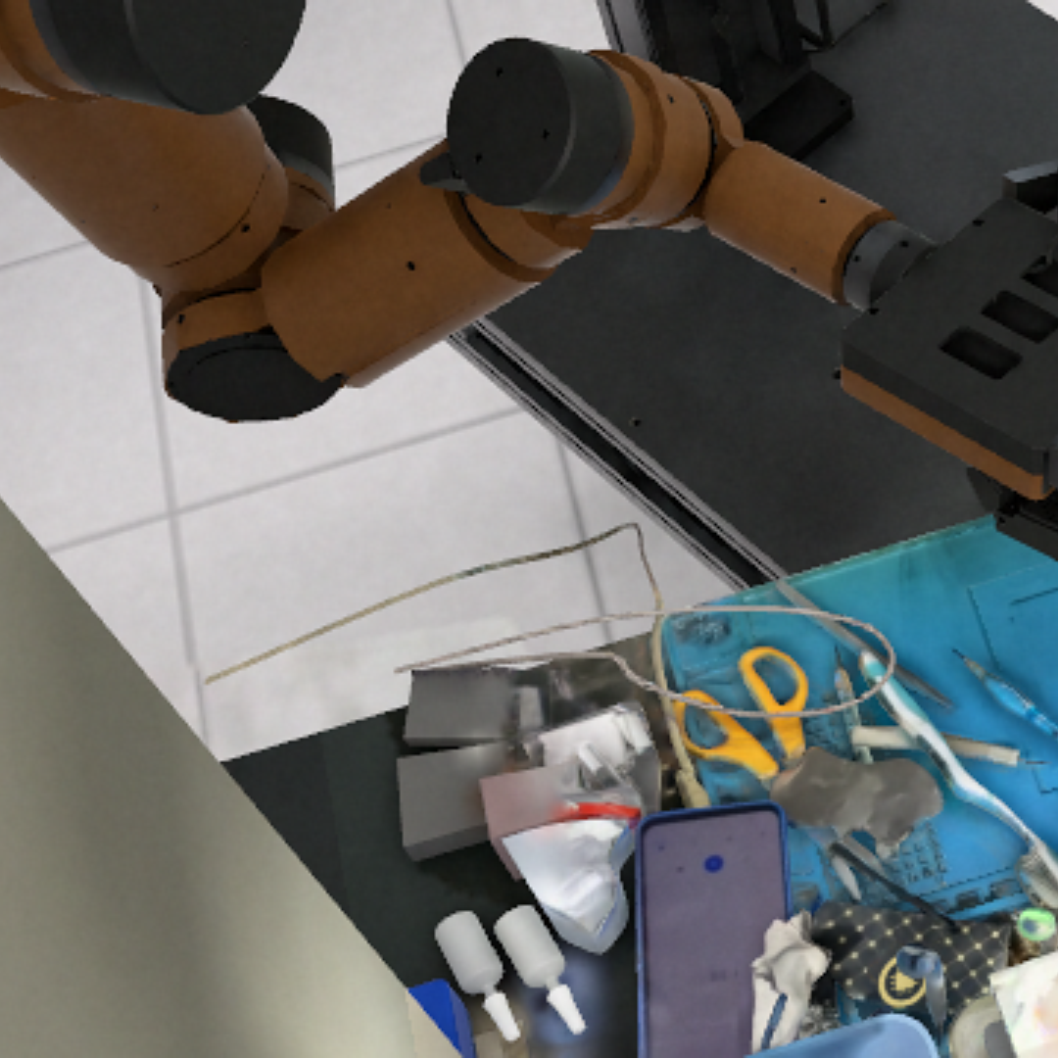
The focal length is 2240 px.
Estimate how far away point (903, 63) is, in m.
1.92
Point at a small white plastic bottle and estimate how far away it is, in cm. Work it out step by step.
Pixel: (533, 933)
Edge pixels: (508, 911), (555, 988)
Span in the image = √((555 − 508)² + (988 − 911)²) = 90 px
Physical span ≈ 4.8 cm
Depth = focal length × physical span ÷ span in the image = 2240 × 4.8 ÷ 90 = 119.5 cm
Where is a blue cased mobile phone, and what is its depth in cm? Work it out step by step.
Pixel: (686, 953)
Edge pixels: (637, 928), (766, 928)
Span in the image = 766 − 637 = 129 px
Physical span ≈ 6.7 cm
Depth = focal length × physical span ÷ span in the image = 2240 × 6.7 ÷ 129 = 116.3 cm
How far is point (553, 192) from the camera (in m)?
1.02
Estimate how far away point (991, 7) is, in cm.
193.6
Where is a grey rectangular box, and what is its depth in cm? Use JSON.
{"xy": [468, 697], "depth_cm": 127.5}
